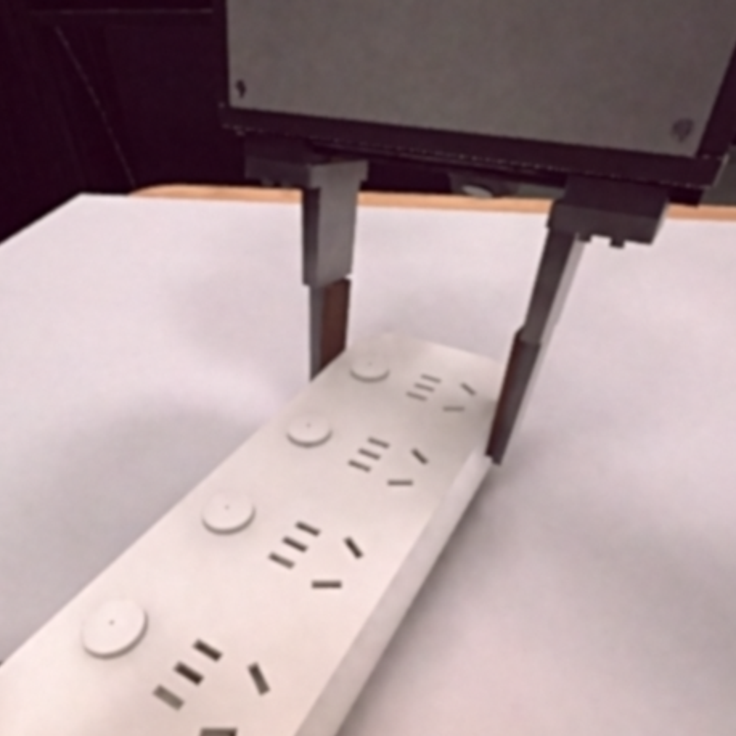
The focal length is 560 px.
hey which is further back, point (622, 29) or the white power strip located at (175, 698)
Point (622, 29)
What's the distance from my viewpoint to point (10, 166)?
Roughly 1.366 metres
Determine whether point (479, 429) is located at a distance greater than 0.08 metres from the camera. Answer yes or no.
Yes
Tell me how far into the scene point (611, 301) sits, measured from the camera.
Roughly 0.337 metres
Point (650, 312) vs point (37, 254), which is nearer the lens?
Point (650, 312)
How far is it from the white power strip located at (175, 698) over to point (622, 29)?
Roughly 0.173 metres
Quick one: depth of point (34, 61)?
Roughly 1.146 metres
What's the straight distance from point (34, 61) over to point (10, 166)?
Roughly 0.318 metres
